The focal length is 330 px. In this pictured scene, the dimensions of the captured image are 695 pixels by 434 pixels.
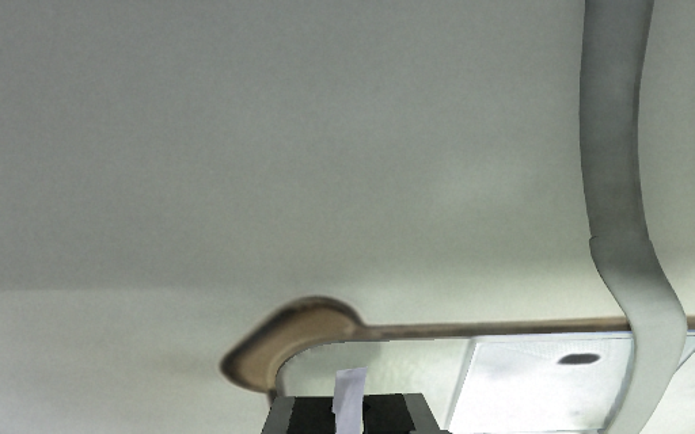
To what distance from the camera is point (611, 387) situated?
0.344 feet

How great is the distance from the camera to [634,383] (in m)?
0.099

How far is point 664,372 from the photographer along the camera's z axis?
9.5 centimetres

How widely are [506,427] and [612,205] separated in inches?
3.76

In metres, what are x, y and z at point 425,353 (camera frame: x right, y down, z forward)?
(0.022, 0.038, 0.093)

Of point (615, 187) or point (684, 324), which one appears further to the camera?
point (684, 324)

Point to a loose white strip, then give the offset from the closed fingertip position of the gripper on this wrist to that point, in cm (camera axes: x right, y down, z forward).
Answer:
(349, 414), offset (0.0, -0.7, -0.8)

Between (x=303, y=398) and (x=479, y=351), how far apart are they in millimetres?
50

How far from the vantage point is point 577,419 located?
4.58 inches

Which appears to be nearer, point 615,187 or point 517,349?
point 615,187

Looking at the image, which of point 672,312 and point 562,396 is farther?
point 562,396

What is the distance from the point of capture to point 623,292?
7.9cm

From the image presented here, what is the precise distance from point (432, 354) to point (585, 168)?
61 millimetres

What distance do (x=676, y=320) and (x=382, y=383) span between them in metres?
0.077

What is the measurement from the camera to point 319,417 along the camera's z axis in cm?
7.0

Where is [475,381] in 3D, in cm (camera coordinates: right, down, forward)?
(3.9, 5.0, 10.1)

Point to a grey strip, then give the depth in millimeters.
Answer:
(622, 235), 67 millimeters

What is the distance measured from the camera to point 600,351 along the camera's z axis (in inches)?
3.71

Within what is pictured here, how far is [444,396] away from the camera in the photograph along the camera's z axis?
106 mm
